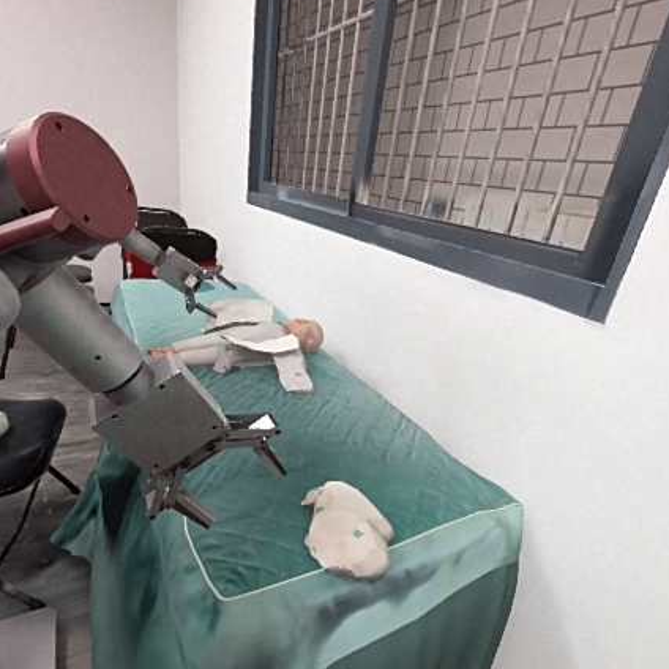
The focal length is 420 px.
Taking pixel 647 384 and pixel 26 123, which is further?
pixel 647 384

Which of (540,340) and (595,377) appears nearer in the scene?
(595,377)

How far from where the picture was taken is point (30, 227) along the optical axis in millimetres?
216

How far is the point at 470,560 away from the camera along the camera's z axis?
26.60 inches

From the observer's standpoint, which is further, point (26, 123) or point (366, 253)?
point (366, 253)

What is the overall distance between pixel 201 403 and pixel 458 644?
0.695 m

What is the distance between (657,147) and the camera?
614 millimetres

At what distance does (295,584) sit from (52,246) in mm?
501

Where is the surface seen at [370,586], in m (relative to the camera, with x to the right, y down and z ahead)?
(0.054, 0.368, 0.563)

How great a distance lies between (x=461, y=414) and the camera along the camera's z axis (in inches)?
36.27

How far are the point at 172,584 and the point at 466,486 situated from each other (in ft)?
1.765

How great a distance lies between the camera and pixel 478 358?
878 millimetres

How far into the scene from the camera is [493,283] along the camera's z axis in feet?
2.775

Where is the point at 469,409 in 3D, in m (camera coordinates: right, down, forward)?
(0.301, 0.179, 0.901)

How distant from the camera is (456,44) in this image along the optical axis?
123.0 centimetres

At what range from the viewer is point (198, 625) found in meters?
0.494

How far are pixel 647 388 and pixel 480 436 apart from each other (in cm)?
34.4
